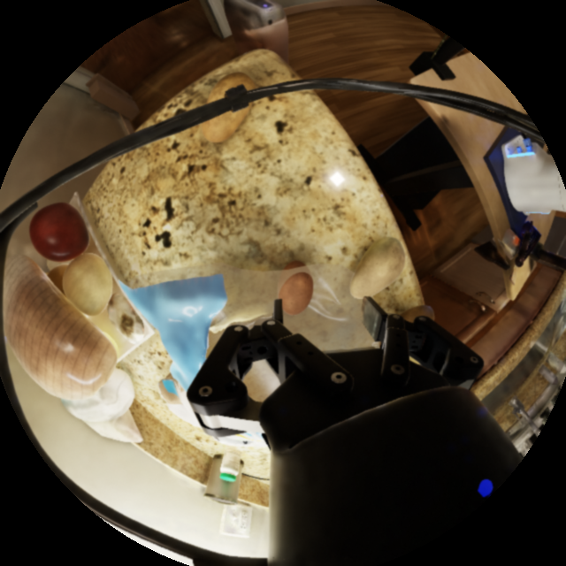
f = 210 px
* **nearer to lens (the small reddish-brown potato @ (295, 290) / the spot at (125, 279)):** the small reddish-brown potato @ (295, 290)
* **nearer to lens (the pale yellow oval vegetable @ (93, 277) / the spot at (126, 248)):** the pale yellow oval vegetable @ (93, 277)
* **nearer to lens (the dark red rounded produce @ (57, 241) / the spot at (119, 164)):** the dark red rounded produce @ (57, 241)
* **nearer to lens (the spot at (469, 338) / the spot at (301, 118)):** the spot at (301, 118)
